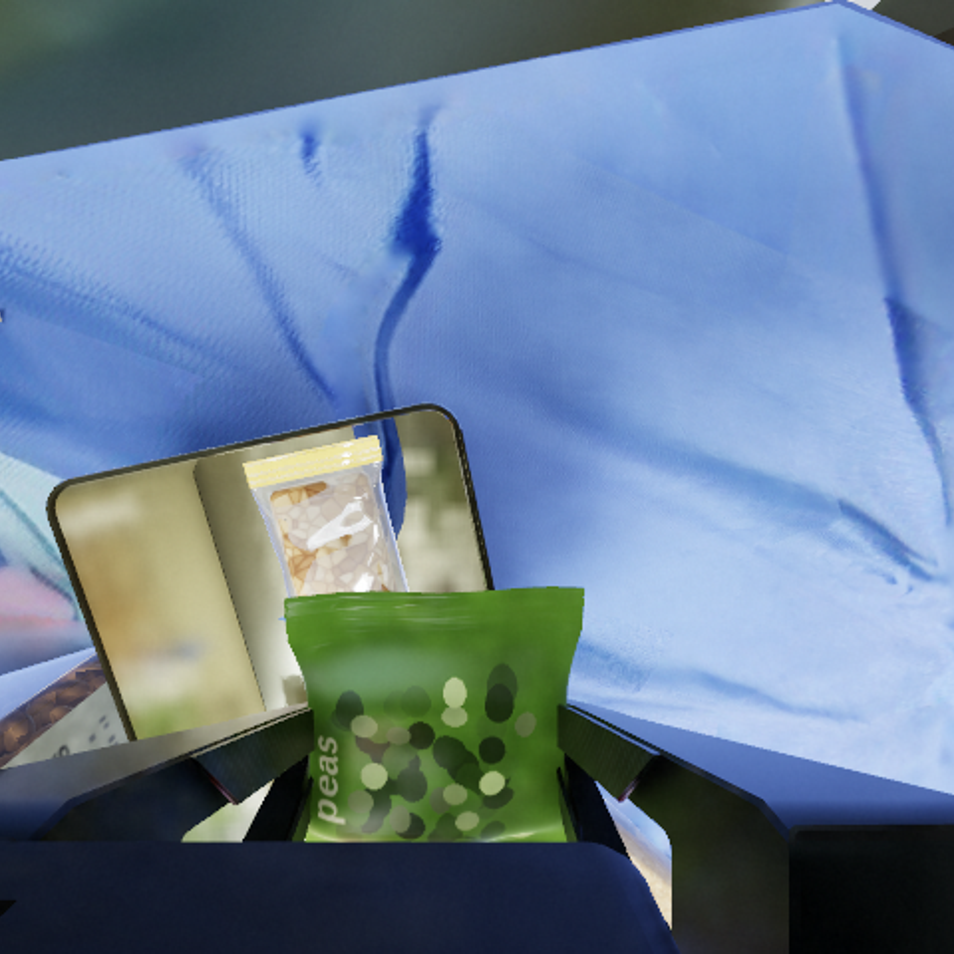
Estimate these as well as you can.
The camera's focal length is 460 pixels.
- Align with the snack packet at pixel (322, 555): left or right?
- Left.
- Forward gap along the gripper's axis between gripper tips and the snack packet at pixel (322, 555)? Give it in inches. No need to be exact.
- 4 inches.
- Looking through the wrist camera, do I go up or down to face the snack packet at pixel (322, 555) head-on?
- Up.
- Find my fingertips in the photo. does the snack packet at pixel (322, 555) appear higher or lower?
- Higher.
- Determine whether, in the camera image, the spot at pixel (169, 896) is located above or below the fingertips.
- Below.
